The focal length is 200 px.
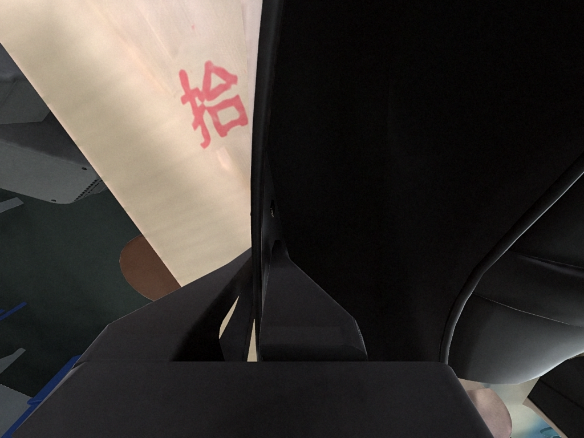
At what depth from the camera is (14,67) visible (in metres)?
0.40

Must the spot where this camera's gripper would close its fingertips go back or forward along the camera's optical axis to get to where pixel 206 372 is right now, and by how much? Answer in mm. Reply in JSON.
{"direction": "back", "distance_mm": 82}

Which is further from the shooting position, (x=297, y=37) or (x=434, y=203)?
(x=297, y=37)

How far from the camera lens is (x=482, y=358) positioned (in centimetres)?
8.6

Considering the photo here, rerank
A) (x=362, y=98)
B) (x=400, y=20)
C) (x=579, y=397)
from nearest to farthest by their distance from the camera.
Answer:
(x=400, y=20), (x=362, y=98), (x=579, y=397)

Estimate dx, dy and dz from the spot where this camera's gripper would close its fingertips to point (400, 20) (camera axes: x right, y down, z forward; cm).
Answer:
(7.6, -13.3, 0.1)

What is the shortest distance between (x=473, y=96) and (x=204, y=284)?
0.370 feet

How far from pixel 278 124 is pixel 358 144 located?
0.07 m

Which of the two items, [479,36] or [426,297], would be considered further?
[426,297]

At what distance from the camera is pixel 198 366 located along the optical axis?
36 millimetres

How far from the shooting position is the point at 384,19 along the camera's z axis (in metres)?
0.13

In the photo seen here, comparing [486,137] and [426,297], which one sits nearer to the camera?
[486,137]

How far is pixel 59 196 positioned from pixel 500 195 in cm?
99.2

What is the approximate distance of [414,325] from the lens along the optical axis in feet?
0.42

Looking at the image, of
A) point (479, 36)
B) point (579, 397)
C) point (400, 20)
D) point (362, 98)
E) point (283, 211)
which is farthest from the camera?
point (579, 397)

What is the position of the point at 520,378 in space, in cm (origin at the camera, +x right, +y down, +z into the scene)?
(9.7, 6.8, 8.7)

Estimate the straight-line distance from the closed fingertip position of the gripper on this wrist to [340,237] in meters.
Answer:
0.11

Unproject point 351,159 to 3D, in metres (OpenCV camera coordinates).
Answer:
(0.050, -0.050, 0.172)

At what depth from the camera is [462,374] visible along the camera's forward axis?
0.305 feet

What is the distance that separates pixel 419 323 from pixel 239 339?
0.335 feet

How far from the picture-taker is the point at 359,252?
0.22 meters

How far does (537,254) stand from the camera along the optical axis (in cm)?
6.0

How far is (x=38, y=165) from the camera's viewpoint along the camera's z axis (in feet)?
1.83

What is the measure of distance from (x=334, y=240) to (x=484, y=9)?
6.83 inches

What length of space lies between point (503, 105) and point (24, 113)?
2.736 feet

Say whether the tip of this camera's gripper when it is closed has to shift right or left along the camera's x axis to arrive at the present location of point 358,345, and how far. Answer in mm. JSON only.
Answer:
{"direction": "right", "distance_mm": 26}

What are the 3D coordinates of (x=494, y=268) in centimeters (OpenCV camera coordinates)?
(6.5, 1.6, 6.6)
